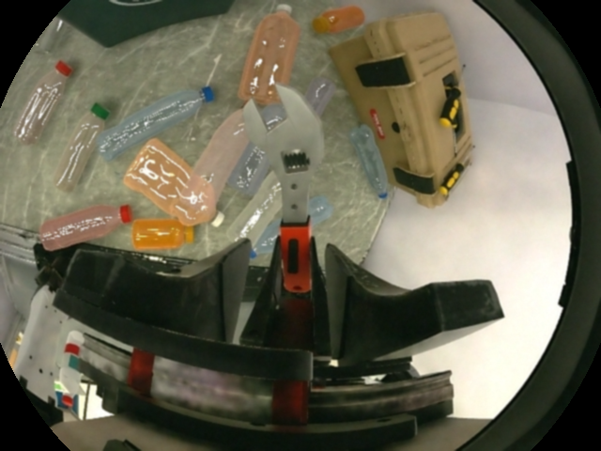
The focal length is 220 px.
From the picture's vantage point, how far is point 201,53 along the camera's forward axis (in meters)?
0.296

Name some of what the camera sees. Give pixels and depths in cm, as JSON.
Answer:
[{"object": "large plastic bottle", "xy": [271, 54], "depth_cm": 29.7}, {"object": "small orange plastic bottle", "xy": [358, 17], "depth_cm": 33.3}, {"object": "empty blue plastic bottle", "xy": [149, 125], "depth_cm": 27.5}]

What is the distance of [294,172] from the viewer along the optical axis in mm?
178

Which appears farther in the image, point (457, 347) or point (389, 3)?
point (457, 347)

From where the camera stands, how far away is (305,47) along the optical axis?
0.376 meters

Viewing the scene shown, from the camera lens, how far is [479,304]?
1.33 inches

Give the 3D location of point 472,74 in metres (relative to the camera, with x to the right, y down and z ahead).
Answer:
(0.488, -0.427, 0.389)

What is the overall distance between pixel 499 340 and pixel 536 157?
51.1 centimetres

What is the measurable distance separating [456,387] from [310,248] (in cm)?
71.4

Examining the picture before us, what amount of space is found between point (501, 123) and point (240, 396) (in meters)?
0.788

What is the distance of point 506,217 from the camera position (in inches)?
16.55

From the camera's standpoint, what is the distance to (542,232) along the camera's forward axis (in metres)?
0.325

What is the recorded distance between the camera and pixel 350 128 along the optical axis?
20.26 inches

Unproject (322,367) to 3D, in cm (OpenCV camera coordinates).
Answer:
(0.8, 5.1, 6.8)

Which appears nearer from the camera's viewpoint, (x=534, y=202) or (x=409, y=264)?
(x=534, y=202)

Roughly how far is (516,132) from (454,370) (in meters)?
0.731

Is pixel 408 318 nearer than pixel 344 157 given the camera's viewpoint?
Yes

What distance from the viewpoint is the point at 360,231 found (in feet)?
2.233
